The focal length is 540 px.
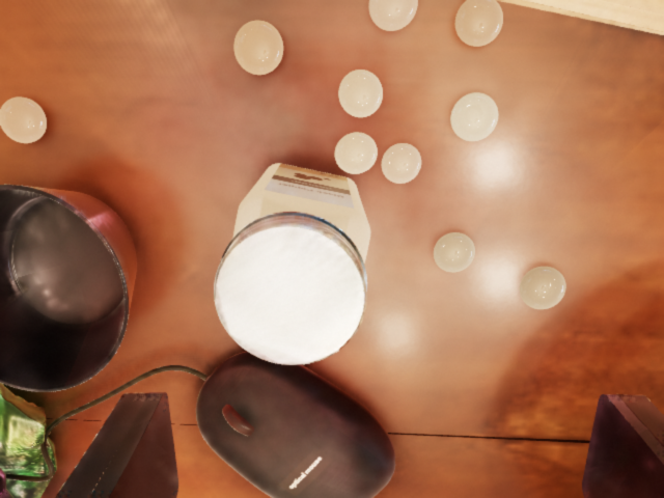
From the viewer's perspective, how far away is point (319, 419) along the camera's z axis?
0.825 feet

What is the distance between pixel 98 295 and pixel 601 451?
23.5 centimetres

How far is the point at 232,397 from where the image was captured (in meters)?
0.255

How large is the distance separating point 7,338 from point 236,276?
16.2cm

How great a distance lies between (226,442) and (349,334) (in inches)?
5.39

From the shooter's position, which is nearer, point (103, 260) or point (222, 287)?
point (222, 287)

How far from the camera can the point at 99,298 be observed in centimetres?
26.2

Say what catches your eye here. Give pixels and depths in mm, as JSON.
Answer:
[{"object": "glass pebble", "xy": [350, 160], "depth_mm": 234}]

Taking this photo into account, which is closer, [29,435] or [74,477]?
[74,477]

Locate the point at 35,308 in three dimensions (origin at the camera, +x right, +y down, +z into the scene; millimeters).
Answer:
(-145, 29, 263)

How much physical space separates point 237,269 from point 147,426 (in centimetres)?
6.9

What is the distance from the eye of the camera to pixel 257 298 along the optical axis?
0.148m

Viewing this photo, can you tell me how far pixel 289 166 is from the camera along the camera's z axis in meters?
0.235

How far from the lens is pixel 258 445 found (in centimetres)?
25.2

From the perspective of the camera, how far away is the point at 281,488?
10.04 inches

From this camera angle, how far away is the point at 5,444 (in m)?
0.266

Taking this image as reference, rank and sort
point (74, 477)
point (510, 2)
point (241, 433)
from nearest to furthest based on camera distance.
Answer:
1. point (74, 477)
2. point (510, 2)
3. point (241, 433)

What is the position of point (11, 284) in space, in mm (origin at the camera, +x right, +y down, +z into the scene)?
(-154, 17, 258)
